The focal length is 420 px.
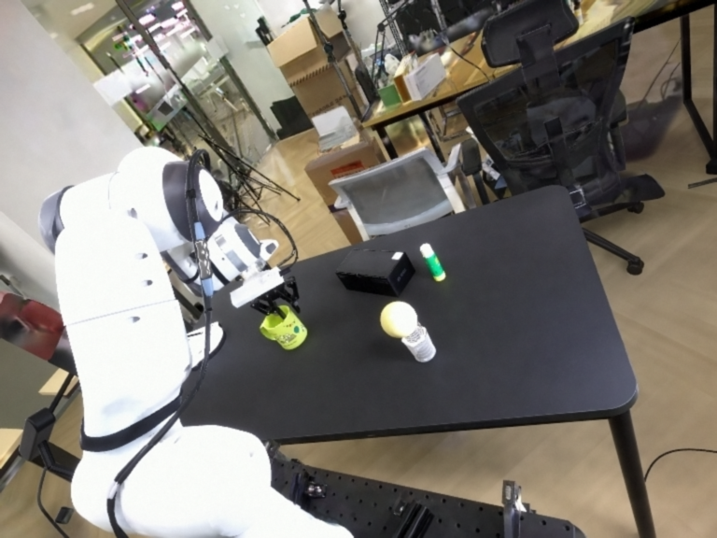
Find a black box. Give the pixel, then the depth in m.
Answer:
(372, 284), 1.162 m

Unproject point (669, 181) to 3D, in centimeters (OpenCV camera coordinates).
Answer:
(145.6, -40.8, 198.0)

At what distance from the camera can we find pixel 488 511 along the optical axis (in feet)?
2.091

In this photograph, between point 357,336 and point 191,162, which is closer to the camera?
point 191,162

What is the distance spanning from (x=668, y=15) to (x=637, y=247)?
0.875m

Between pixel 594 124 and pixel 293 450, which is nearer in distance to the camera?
pixel 594 124

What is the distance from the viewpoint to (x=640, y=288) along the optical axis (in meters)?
1.654

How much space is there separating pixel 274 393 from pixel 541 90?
1.164 meters

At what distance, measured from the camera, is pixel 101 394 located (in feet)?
1.368

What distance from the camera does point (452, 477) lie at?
4.817ft

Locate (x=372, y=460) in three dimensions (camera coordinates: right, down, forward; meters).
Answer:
(0.057, 0.751, 1.657)

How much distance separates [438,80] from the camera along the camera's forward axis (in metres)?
2.042

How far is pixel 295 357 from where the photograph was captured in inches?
45.61

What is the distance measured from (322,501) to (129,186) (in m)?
0.629

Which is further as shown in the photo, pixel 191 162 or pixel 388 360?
pixel 388 360

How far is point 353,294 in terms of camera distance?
1.241 m

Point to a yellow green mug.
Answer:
[289,326]

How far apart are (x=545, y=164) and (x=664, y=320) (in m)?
0.709

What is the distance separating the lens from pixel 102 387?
416mm
